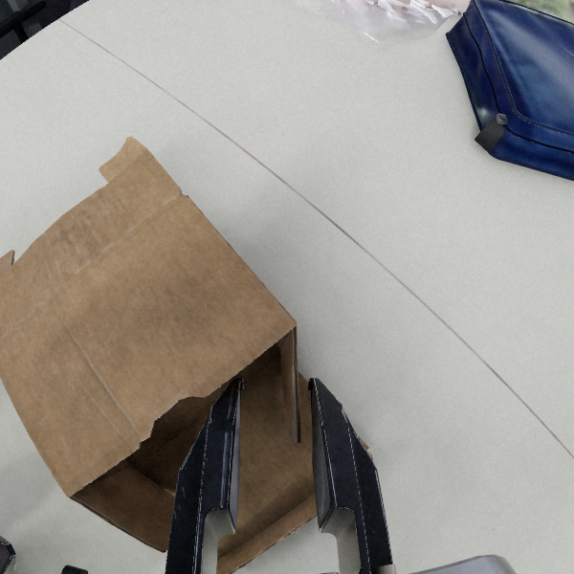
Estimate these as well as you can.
viewer distance to the clear plastic bag near <418, 1>: 27 cm
distance camera to the dark blue pouch near <517, 67>: 19 cm
sensor-to-spot at pixel <381, 533> distance: 8 cm
the spot at pixel <52, 559> depth: 14 cm
the spot at pixel <355, 359> range from camera: 18 cm
farthest of the spot at pixel <78, 210> and the spot at pixel <152, 538>: the spot at pixel <78, 210>
